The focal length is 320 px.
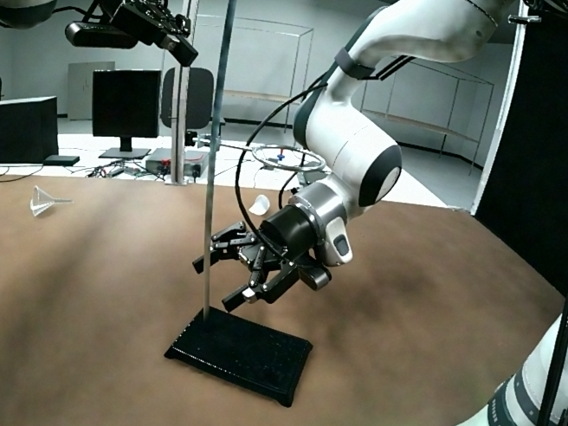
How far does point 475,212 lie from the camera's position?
1257mm

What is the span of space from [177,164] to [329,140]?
740mm

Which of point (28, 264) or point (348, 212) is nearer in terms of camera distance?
point (348, 212)

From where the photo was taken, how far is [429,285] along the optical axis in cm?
72.3

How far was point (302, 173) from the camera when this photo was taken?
127.7 centimetres

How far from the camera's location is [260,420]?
0.370 metres

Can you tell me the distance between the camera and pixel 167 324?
0.507m

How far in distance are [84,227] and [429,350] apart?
862 millimetres

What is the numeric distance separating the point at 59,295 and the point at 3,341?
153 mm

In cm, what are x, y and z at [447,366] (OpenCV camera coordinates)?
(29.7, 27.9, 48.4)

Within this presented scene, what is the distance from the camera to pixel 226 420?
362mm

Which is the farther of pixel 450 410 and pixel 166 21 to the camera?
pixel 450 410

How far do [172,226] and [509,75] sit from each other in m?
1.399

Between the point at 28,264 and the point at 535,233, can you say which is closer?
the point at 28,264

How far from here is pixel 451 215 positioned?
1212mm

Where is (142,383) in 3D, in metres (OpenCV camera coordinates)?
(-0.208, 0.244, 0.389)

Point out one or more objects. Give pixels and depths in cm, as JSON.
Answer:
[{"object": "screen", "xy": [126, 93], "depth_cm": 121.1}, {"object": "dark flat box", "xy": [50, 160], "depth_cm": 110.8}, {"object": "clear funnel", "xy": [45, 199], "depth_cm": 74.6}, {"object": "black rectangular slab", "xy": [232, 337], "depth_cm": 48.1}]

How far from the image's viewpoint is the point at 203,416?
14.24 inches
